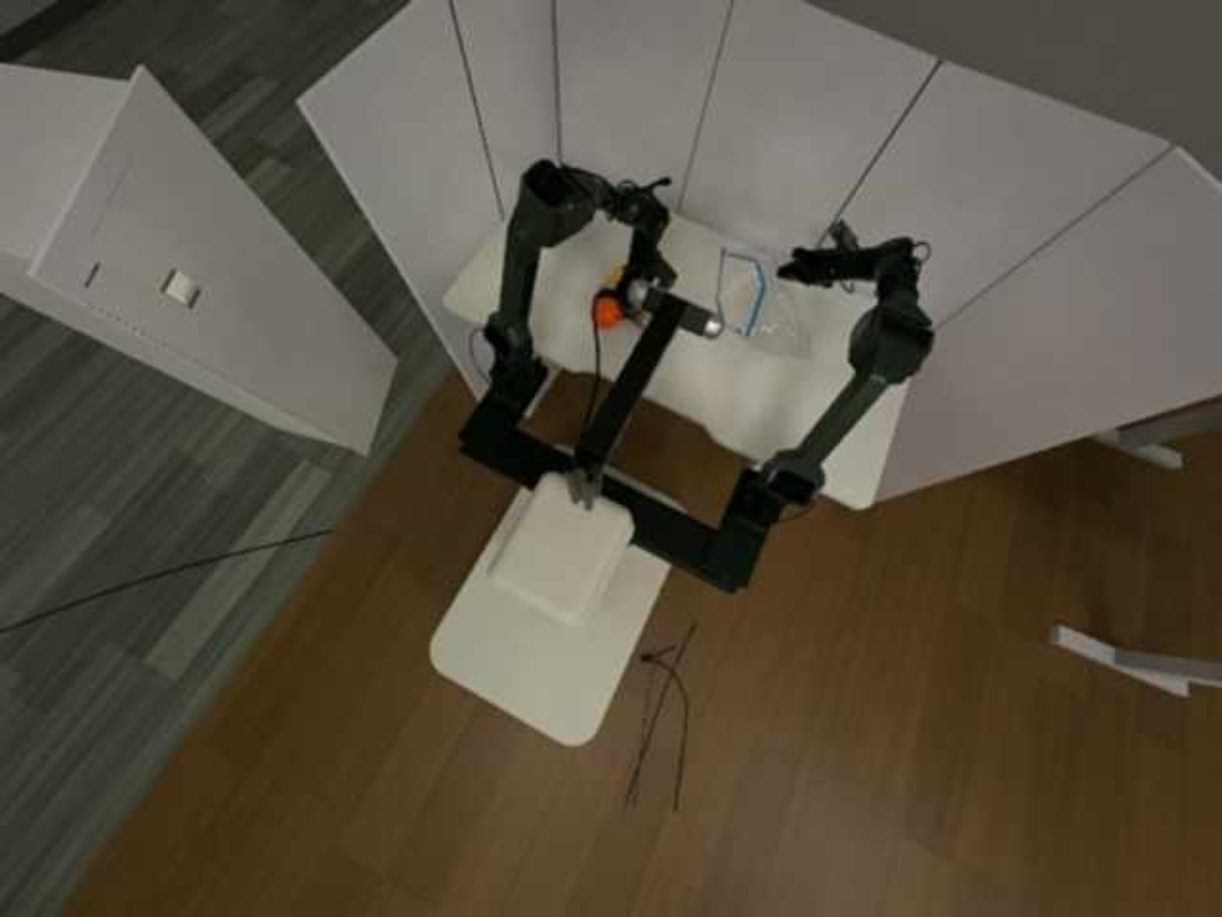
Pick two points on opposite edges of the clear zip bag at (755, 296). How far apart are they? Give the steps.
True span ≈ 27.6 cm
Edges: (740, 250), (775, 358)
Span in the image = √((775 − 740)² + (358 − 250)²) = 114 px
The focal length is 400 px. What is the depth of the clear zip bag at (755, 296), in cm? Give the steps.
Depth = focal length × true span / span in the image = 400 × 27.6 / 114 = 96.8 cm
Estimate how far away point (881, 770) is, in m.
1.429
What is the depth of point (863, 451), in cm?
98.4
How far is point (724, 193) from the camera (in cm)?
107.5
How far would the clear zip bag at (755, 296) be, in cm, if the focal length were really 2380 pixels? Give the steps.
Depth = focal length × true span / span in the image = 2380 × 27.6 / 114 = 576.2 cm
